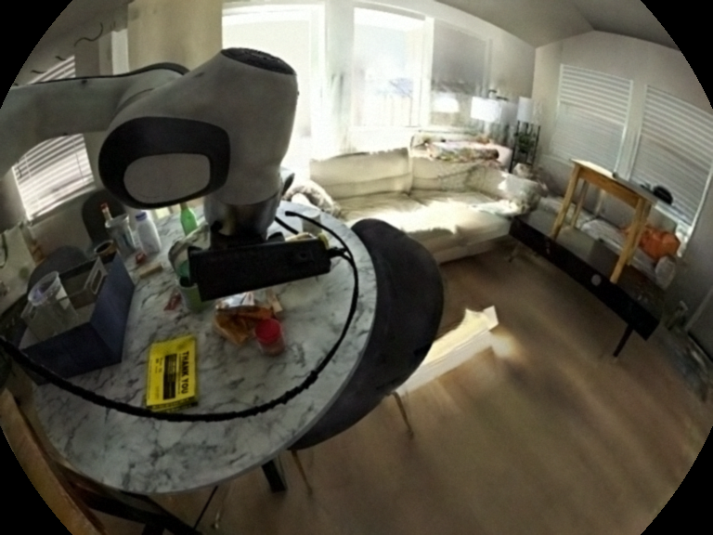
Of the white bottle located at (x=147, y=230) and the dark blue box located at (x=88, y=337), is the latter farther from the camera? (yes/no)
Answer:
No.
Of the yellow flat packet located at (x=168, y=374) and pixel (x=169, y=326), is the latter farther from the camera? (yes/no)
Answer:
Yes.
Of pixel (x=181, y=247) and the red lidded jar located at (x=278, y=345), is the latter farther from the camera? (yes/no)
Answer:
No.
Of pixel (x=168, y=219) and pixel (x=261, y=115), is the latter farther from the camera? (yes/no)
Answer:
No.
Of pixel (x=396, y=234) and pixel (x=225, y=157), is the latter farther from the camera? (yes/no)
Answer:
No.
